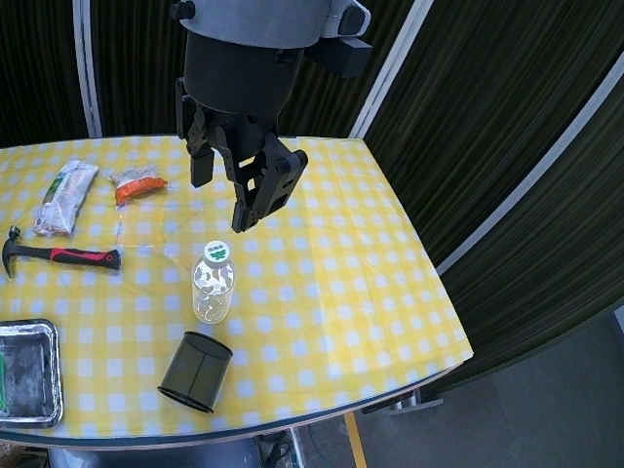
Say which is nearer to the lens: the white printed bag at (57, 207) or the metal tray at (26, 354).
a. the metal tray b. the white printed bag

a. the metal tray

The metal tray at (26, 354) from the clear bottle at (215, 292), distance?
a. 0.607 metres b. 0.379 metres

b. 0.379 metres

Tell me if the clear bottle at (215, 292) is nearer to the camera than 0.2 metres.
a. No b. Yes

a. No

